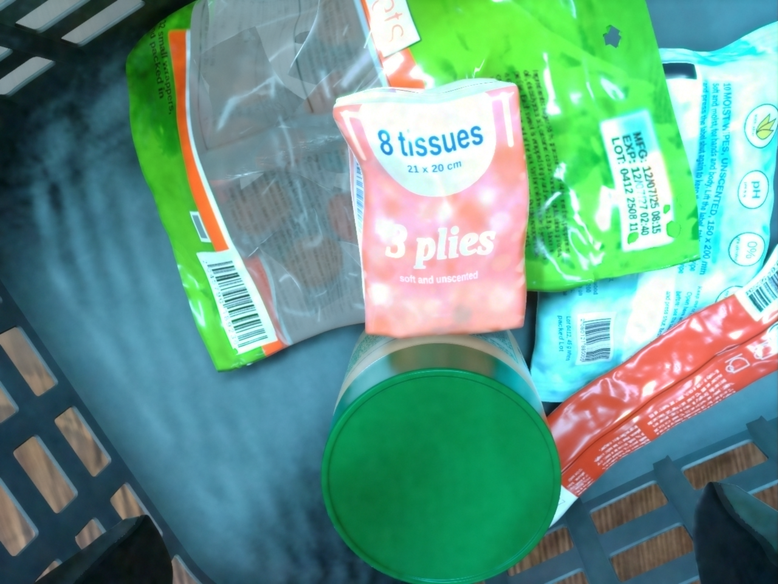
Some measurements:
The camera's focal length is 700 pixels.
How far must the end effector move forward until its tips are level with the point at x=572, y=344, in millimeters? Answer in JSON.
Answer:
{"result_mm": 137}
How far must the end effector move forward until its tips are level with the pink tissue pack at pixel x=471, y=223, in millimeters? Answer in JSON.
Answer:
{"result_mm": 106}
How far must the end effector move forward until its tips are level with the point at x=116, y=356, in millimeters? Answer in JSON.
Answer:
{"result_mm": 162}
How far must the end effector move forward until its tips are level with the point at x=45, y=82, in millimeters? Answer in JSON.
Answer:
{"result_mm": 170}
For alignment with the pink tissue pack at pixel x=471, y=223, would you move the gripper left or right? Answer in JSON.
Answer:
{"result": "right"}
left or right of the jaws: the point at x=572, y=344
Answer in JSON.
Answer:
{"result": "right"}
